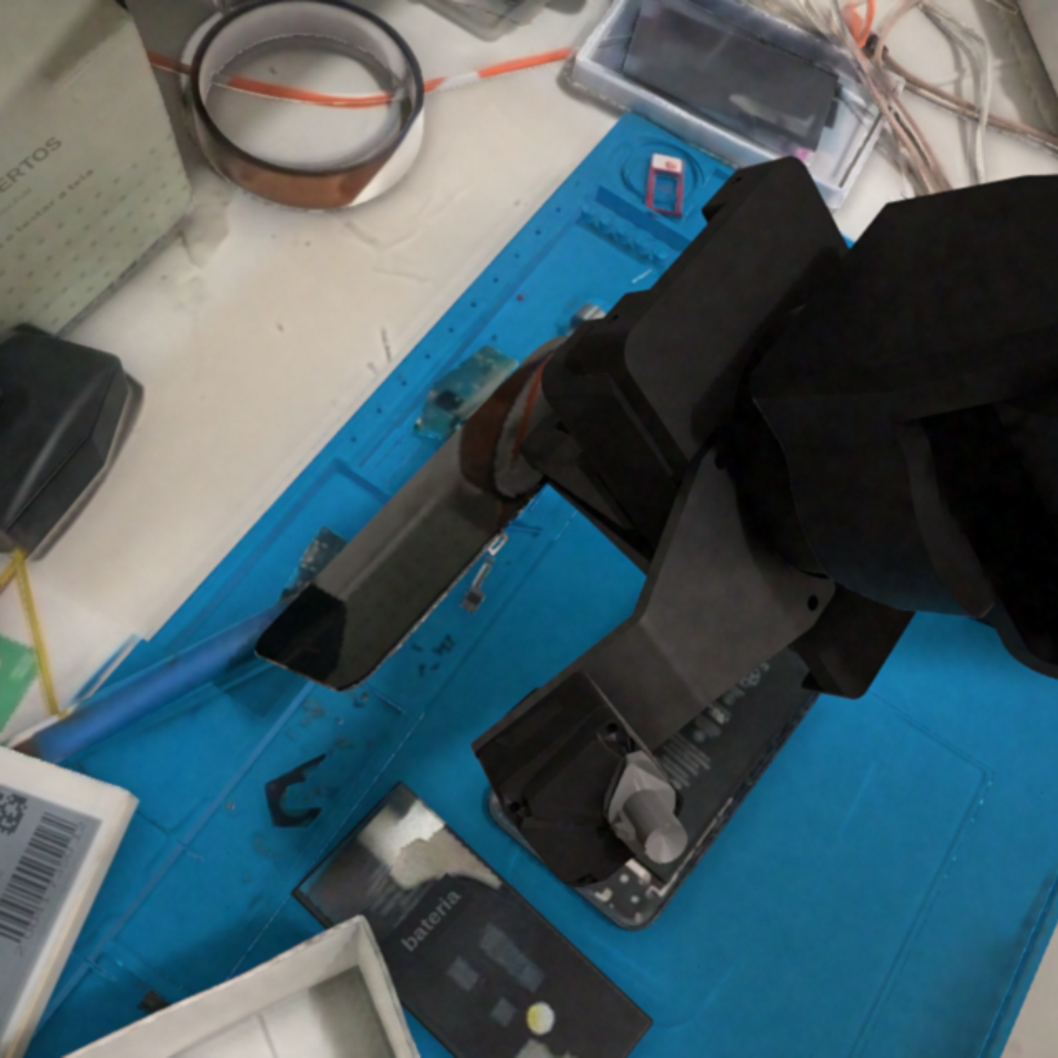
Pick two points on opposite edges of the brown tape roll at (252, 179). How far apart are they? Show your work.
True size ≈ 8.9 cm
Edges: (192, 105), (423, 105)
Apparent size = 423 − 192 = 231 px
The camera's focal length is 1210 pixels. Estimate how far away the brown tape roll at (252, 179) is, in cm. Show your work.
Distance = focal length × true size / apparent size = 1210 × 8.9 / 231 = 46.6 cm
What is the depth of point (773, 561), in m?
0.242
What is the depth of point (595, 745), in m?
0.201
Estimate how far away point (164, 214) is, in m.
0.455
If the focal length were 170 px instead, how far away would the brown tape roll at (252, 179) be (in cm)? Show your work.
Distance = focal length × true size / apparent size = 170 × 8.9 / 231 = 6.5 cm
